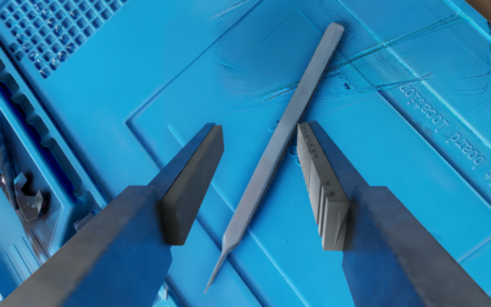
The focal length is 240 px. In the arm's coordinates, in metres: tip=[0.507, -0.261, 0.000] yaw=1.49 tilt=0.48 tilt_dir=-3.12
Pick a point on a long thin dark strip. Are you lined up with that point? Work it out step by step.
Long thin dark strip: pixel (8, 171)
Spot straight below the gripper: (266, 145)
Offset right in the image ≈ -0.158 m
Offset up in the image ≈ -0.015 m
Image right, in the arm's axes = (cos(yaw), sin(yaw)) = (cos(1.49), sin(1.49)) = (0.081, 0.997)
Image up, in the arm's axes = (-sin(yaw), cos(yaw)) = (-0.997, 0.081)
Move = offset right * image right + offset up * image up = -0.158 * (0.081, 0.997) + (-0.015) * (-0.997, 0.081) = (0.002, -0.159) m
Goal = tip + move = (0.507, -0.261) + (0.002, -0.159) = (0.509, -0.420) m
Distance to move = sqrt(0.002^2 + (-0.159)^2) = 0.159 m
Lined up (within 0.02 m)? 0.159 >= 0.02, so no
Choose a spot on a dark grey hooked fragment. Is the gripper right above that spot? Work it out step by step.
Dark grey hooked fragment: pixel (36, 205)
Spot straight below the gripper: (266, 145)
Offset right in the image ≈ -0.138 m
Offset up in the image ≈ -0.035 m
Image right, in the arm's axes = (cos(yaw), sin(yaw)) = (cos(1.49), sin(1.49)) = (0.081, 0.997)
Image up, in the arm's axes = (-sin(yaw), cos(yaw)) = (-0.997, 0.081)
Move = offset right * image right + offset up * image up = -0.138 * (0.081, 0.997) + (-0.035) * (-0.997, 0.081) = (0.024, -0.140) m
Goal = tip + move = (0.507, -0.261) + (0.024, -0.140) = (0.531, -0.401) m
Distance to move = sqrt(0.024^2 + (-0.140)^2) = 0.142 m
Lined up (within 0.02 m)? 0.142 >= 0.02, so no
